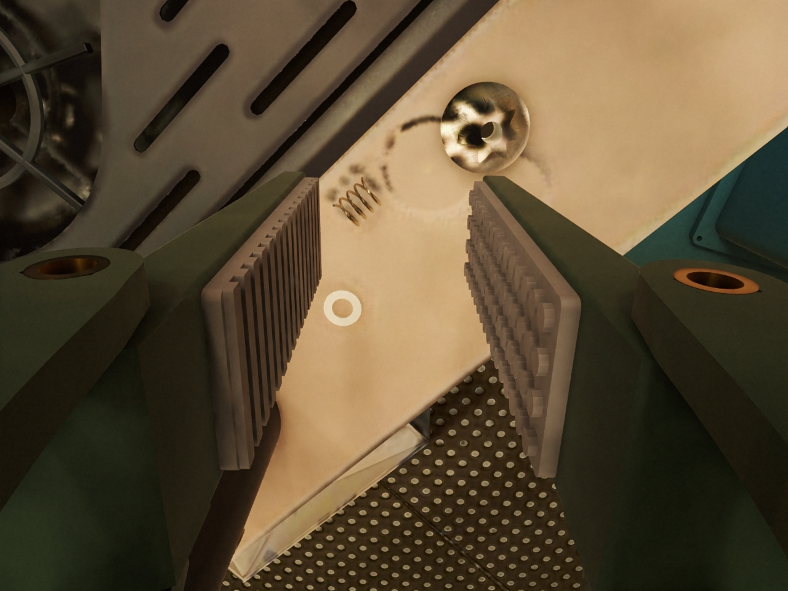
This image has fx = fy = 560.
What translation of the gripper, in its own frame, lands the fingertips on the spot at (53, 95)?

left: 4.8 inches, up: 1.0 inches and forward: 3.7 inches

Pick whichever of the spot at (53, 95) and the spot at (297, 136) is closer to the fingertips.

the spot at (297, 136)

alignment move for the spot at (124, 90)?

left: 3.3 inches and up: 1.0 inches

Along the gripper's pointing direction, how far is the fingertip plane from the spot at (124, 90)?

approx. 2.7 inches

